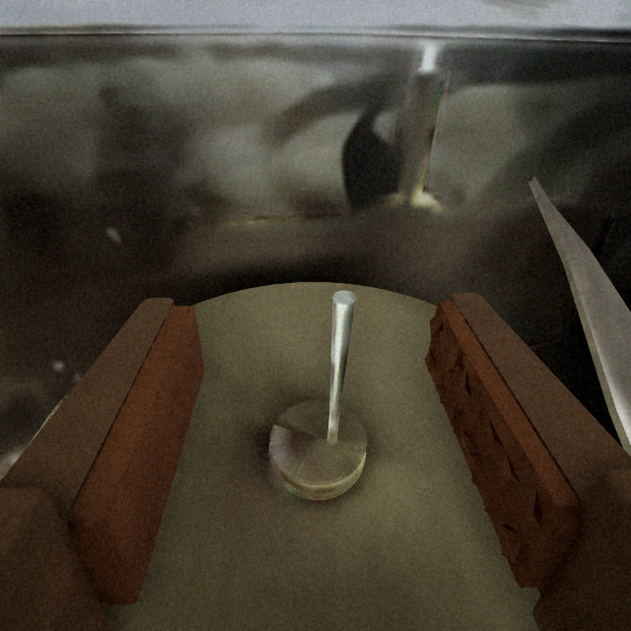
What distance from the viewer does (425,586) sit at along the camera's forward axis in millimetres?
61

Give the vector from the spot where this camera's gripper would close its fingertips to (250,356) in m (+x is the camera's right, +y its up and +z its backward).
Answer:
(-0.014, -0.005, -0.027)

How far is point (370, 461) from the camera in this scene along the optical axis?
2.99 inches

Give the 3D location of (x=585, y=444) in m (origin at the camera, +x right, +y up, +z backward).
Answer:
(0.025, -0.012, -0.040)

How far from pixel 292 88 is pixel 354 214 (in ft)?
0.121

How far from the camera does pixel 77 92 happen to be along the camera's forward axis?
0.337 ft

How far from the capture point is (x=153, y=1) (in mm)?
87

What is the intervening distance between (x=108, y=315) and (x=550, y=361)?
139mm

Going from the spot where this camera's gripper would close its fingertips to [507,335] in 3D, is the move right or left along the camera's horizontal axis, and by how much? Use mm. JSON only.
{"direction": "right", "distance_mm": 24}

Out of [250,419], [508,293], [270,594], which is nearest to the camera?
[270,594]

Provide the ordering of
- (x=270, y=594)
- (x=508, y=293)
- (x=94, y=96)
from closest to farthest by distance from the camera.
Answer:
(x=270, y=594), (x=94, y=96), (x=508, y=293)

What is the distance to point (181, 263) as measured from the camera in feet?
0.408

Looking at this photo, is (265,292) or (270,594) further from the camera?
(265,292)

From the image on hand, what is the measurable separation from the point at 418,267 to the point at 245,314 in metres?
0.058

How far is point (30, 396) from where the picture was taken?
120 mm

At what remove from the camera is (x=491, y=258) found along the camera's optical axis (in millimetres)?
138

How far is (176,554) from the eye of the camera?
0.064 meters

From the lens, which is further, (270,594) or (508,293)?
(508,293)

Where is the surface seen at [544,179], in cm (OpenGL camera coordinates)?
(6.5, 3.9, -12.7)

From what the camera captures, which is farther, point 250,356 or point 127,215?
point 127,215

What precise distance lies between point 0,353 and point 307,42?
0.111m

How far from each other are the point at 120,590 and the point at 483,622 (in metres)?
0.046

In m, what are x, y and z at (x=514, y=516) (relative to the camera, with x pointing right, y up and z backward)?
(0.019, -0.019, -0.042)

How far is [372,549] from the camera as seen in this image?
0.212 ft

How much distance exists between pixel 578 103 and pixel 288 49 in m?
0.073

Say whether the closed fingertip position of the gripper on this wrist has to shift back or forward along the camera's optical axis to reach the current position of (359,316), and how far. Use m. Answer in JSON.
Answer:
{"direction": "forward", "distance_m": 0.038}

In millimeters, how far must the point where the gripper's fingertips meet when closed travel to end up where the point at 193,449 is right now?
30
